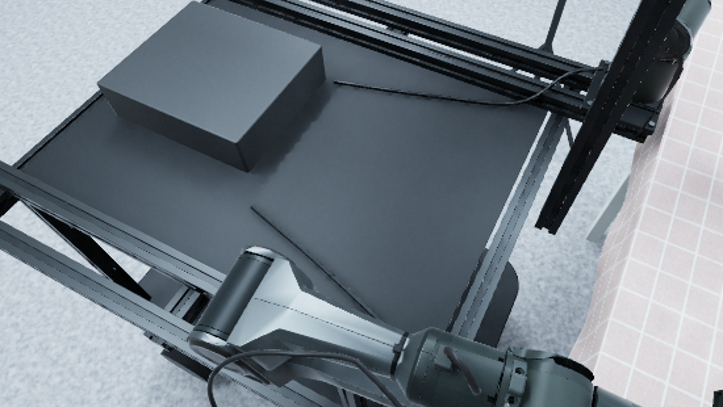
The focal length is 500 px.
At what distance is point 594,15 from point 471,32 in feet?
4.961

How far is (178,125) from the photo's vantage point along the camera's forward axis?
752mm

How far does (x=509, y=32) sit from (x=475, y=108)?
4.603 ft

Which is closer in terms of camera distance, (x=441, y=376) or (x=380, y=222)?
(x=441, y=376)

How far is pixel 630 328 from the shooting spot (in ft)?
1.918

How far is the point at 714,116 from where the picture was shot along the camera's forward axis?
765 millimetres

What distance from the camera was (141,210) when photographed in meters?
0.735

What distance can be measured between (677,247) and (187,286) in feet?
2.129

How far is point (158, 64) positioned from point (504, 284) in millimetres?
888

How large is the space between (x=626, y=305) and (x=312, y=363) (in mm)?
406

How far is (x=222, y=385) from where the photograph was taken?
131.2 cm

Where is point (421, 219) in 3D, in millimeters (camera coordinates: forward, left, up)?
(704, -85, -23)

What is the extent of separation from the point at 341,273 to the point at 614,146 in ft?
4.578

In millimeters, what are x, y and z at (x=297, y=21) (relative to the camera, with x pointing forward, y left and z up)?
(956, 117, 339)

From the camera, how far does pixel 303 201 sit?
731 millimetres

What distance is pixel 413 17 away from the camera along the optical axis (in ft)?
3.001

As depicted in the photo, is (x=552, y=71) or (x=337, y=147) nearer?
(x=337, y=147)

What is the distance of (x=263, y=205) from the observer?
0.730 meters

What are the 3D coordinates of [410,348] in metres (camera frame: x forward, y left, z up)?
(0.357, -0.036, -0.105)

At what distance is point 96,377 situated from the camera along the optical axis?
4.401 feet

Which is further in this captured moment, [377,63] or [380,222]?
[377,63]

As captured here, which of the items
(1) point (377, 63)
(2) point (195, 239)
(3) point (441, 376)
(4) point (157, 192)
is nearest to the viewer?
(3) point (441, 376)

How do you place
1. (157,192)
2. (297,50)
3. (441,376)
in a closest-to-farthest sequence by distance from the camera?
1. (441,376)
2. (157,192)
3. (297,50)
